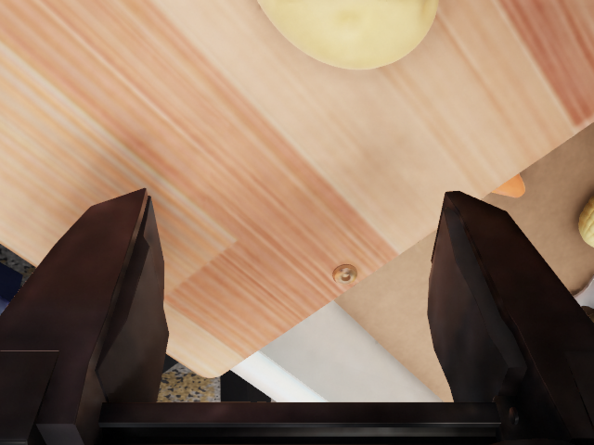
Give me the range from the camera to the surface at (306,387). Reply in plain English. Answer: The depth at the surface at (306,387) is 22.9 cm.
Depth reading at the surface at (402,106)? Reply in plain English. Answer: The photo places the surface at (402,106) at a depth of 15.5 cm.
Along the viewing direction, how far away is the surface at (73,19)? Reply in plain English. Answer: Measured from the camera, the surface at (73,19) is 13.5 cm away.
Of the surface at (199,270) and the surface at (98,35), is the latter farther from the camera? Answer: No.
